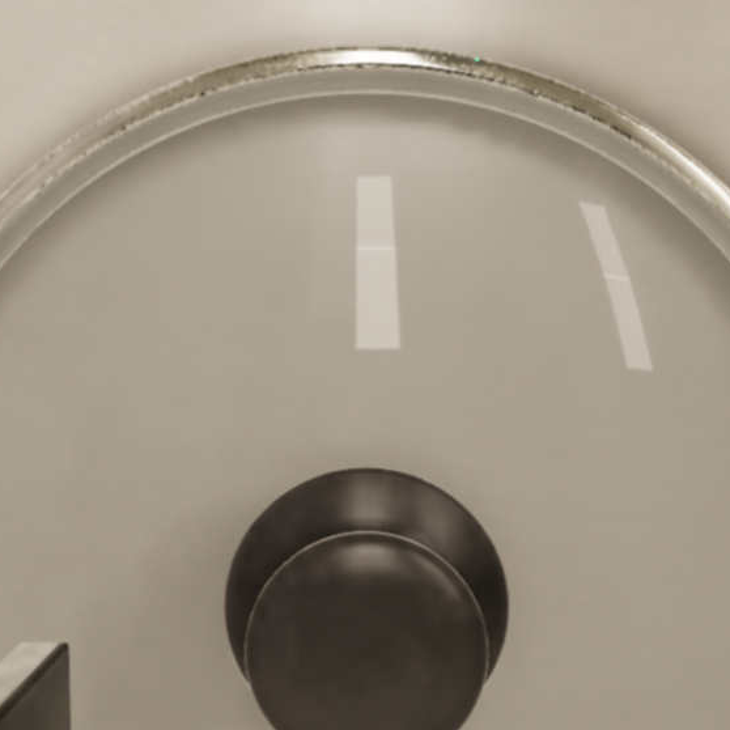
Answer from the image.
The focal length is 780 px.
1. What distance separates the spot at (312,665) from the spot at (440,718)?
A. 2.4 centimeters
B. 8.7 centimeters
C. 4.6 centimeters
A. 2.4 centimeters
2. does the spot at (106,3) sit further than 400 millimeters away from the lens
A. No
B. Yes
A. No
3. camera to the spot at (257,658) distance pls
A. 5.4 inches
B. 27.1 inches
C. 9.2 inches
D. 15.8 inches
A. 5.4 inches
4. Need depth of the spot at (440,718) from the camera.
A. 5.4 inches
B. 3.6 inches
A. 5.4 inches
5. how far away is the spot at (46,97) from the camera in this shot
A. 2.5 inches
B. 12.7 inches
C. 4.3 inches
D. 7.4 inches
D. 7.4 inches
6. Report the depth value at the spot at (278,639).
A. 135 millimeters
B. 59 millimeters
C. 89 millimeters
A. 135 millimeters
